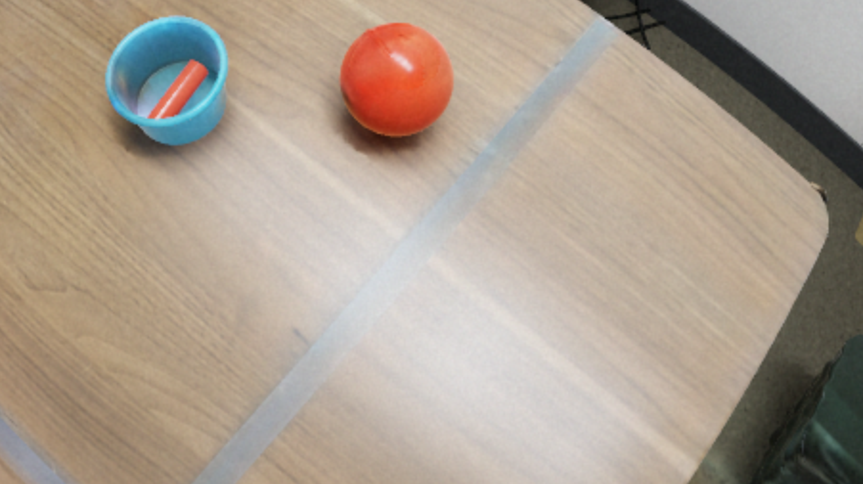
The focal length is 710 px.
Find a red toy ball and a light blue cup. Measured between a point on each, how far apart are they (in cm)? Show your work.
Red toy ball: pixel (402, 88), depth: about 37.1 cm
Light blue cup: pixel (173, 37), depth: about 40.9 cm
Difference in the image plane: about 14.8 cm
Depth difference = 40.9 - 37.1 = 3.8 cm
Distance = sqrt(difference in the image plane^2 + depth difference^2) = sqrt(14.8^2 + 3.8^2) = 15.3 cm
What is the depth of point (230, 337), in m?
0.391
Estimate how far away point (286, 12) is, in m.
0.450
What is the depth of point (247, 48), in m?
0.441
